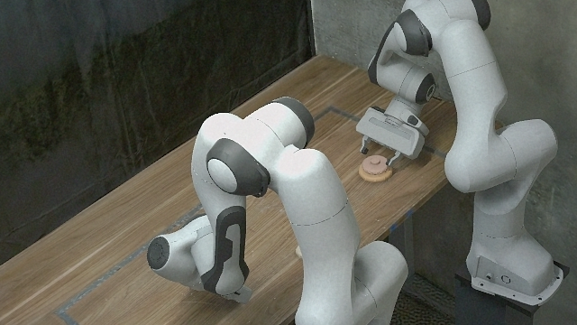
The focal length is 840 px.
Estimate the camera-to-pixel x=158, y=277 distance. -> 7.0 ft
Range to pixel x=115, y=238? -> 7.4 ft
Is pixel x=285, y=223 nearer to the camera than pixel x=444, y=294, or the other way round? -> pixel x=285, y=223
